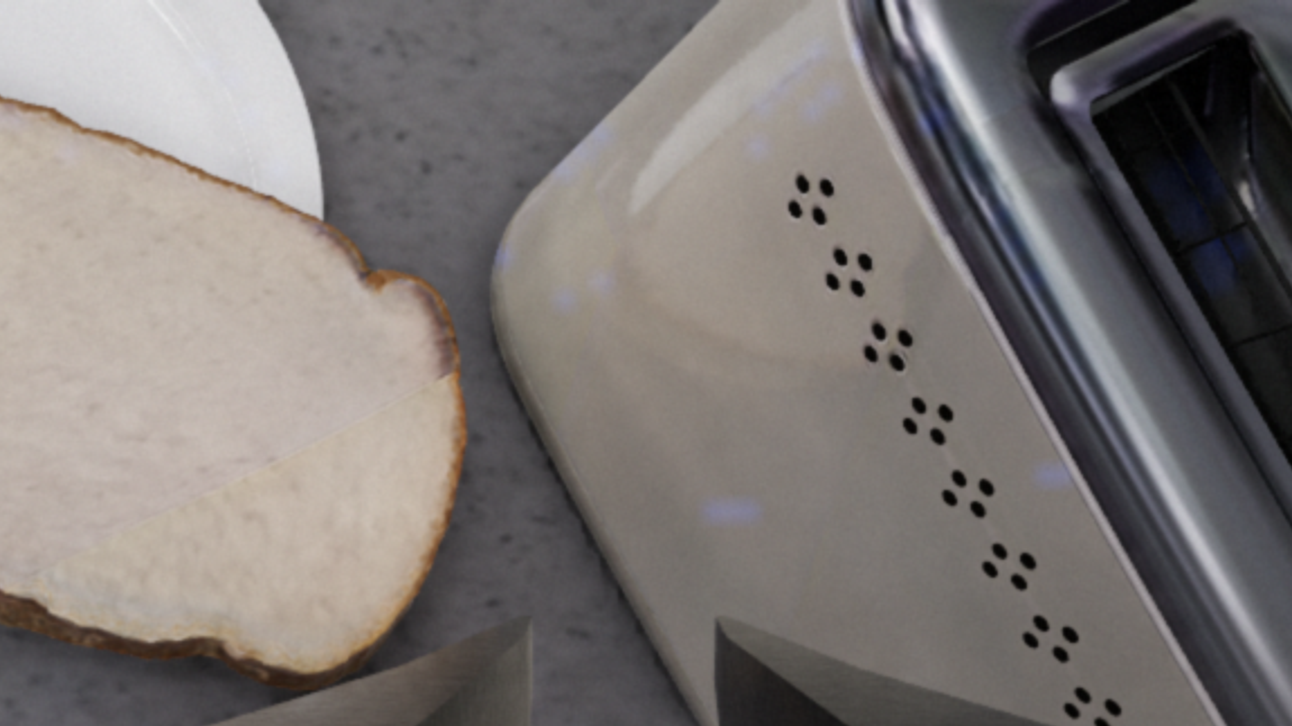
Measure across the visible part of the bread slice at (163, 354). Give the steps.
True size ≈ 10.6 cm
Endpoints: (85, 644), (213, 175)
Size in the image = sqrt((213 - 85)^2 + (644 - 175)^2) = 486 px
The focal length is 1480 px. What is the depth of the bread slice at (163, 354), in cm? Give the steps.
Distance = focal length * true size / size in the image = 1480 * 10.6 / 486 = 32.3 cm
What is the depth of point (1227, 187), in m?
0.258
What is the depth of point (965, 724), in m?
0.136
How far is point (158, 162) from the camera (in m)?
0.324
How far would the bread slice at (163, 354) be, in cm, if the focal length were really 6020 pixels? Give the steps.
Distance = focal length * true size / size in the image = 6020 * 10.6 / 486 = 131.3 cm
